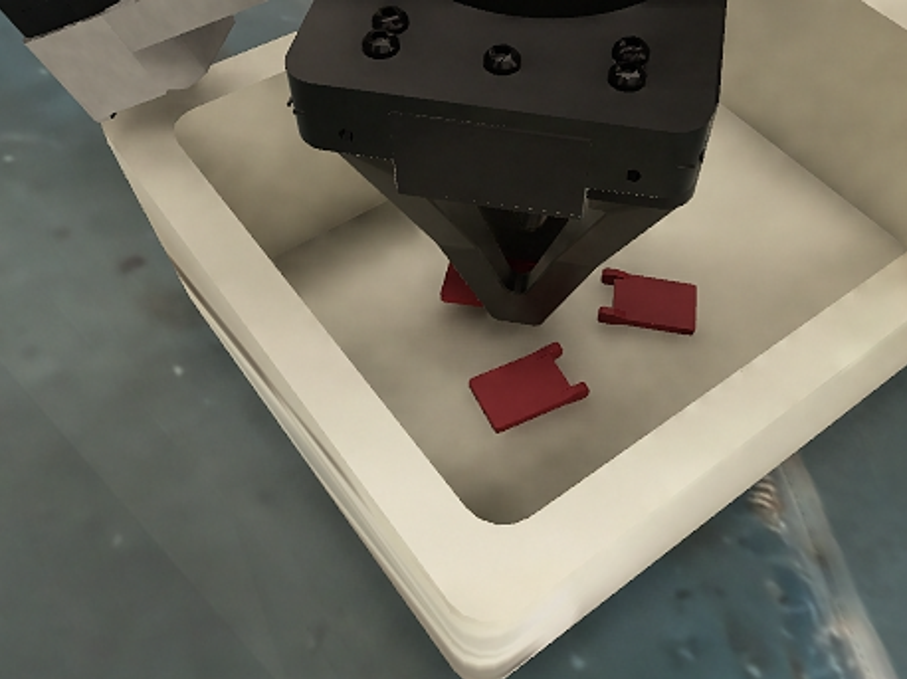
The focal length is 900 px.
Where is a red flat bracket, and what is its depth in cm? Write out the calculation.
Pixel: (642, 291)
Edge pixels: (614, 296), (696, 308)
Size in pixels = sqrt((696 - 614)^2 + (308 - 296)^2) = 83 px
True size ≈ 2.3 cm
Depth = focal length * true size / size in pixels = 900 * 2.3 / 83 = 24.9 cm
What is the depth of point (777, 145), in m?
0.29
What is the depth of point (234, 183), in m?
0.23
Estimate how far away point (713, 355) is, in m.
0.25
